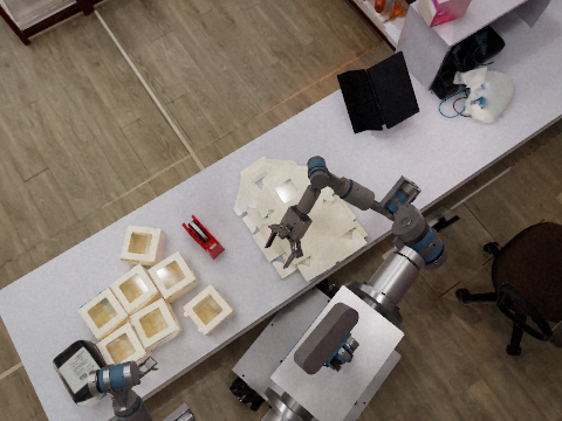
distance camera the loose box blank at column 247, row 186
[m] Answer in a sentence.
From the lens, the loose box blank at column 247, row 186 is about 1.92 metres away.
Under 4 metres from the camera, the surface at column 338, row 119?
Yes
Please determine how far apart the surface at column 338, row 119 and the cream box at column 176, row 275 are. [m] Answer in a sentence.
The actual distance between the surface at column 338, row 119 and the cream box at column 176, row 275 is close to 0.94 metres.
